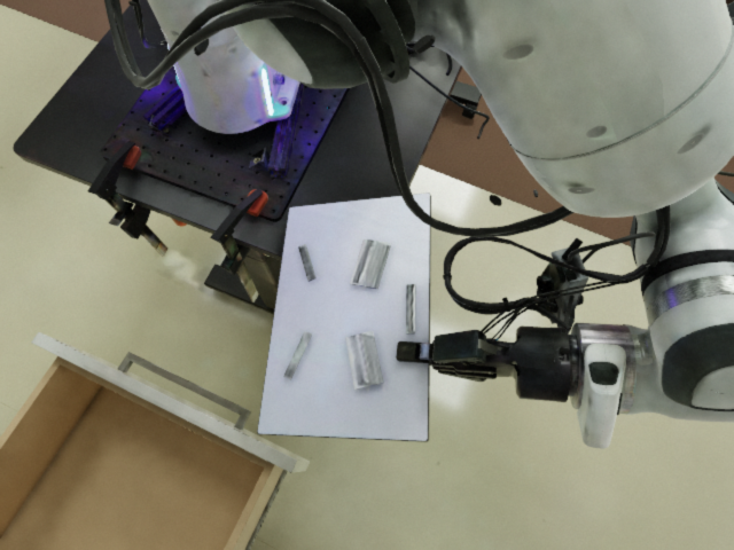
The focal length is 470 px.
Q1. Whats the length of the flat white board at <311, 376>
Measure in inches.
A1. 11.7

Q2. The flat white board at <311, 376> less wide than 10 inches?
A2. Yes.

Q3. depth from camera for the flat white board at <311, 376>
Measure in inches.
A3. 21.6

